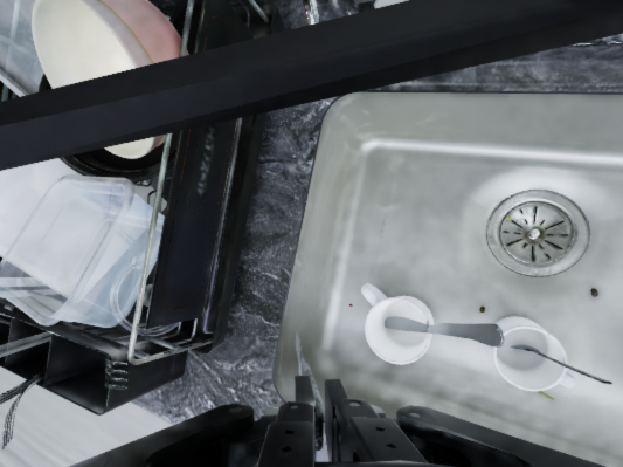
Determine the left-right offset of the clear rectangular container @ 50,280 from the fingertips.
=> Left 0.293m.
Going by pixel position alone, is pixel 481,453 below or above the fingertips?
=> Below.
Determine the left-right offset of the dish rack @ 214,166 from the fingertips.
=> Left 0.098m.
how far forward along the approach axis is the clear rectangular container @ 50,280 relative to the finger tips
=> 0.256m.
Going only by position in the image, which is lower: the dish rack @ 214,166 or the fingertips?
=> The fingertips.
